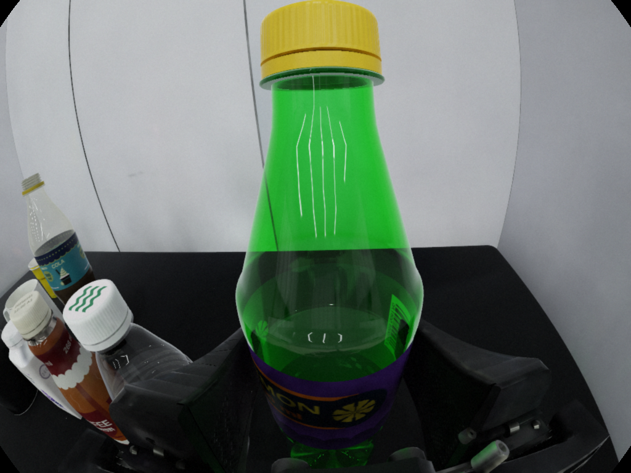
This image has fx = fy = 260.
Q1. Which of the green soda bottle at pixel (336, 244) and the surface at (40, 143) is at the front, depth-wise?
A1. the green soda bottle at pixel (336, 244)

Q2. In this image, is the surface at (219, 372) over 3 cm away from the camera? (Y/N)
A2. Y

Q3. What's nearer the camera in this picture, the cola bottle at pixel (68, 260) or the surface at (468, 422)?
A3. the surface at (468, 422)

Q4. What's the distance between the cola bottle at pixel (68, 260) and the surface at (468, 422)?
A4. 33.7 cm

